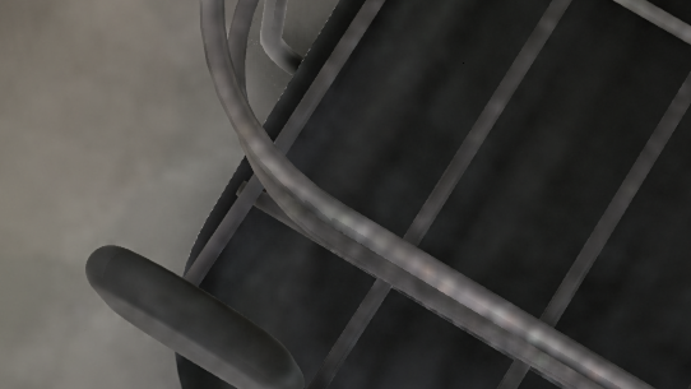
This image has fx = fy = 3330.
**30 cm — is the dish rack seen at (x=124, y=277) closer than that to the camera? Format: JSON**
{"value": false}

**Say the depth of the point at (x=550, y=143). In cm, please. Format: JSON**
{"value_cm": 66.5}

**What's the depth of the point at (x=618, y=137) in this frame, in cm? Format: JSON**
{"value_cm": 66.6}

**Depth of the point at (x=73, y=12) from the viewer, in cm? Format: JSON**
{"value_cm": 69.5}

**If I'm looking through this camera, how far away is the point at (x=42, y=129), in cm? Format: JSON**
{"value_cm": 68.7}

**What's the range from the camera to the point at (x=564, y=22), in cm? Format: JSON**
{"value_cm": 67.3}

**The point at (x=395, y=291) is how far from the camera, in cm? Format: JSON**
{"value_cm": 65.5}

